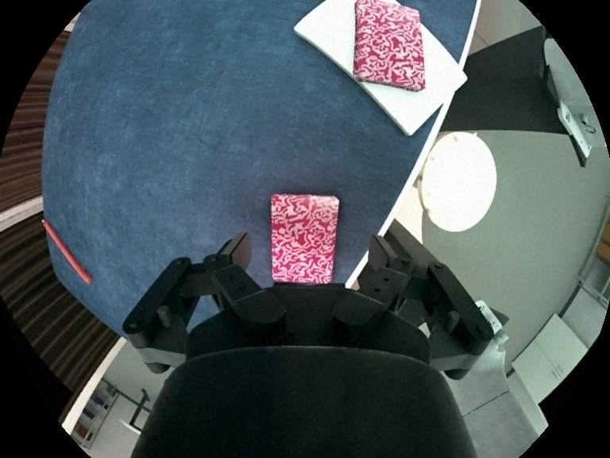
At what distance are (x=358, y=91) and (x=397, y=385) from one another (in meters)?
0.197

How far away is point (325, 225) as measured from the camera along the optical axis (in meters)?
0.191

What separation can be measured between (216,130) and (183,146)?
39 millimetres

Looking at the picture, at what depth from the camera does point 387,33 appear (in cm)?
11.7

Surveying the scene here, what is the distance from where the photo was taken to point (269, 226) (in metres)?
0.204

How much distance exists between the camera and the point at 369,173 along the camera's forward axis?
18.2 cm

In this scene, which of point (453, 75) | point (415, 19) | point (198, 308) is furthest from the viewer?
point (198, 308)

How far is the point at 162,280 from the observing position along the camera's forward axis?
0.083 meters

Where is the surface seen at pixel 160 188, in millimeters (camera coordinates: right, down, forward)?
(-156, -44, 193)

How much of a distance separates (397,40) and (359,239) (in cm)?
18.9

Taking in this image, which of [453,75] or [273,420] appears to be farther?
[453,75]

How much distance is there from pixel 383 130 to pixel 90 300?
23.55 inches

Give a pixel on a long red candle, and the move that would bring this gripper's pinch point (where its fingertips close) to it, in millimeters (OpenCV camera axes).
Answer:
(68,254), offset (-459, 40, 76)

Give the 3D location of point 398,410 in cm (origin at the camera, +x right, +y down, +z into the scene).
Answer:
(1.2, 2.3, 1.9)

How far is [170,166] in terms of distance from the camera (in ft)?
0.606

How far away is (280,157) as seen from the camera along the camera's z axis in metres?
0.181

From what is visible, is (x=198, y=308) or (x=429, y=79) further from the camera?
(x=198, y=308)

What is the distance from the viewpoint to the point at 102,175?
7.37 inches
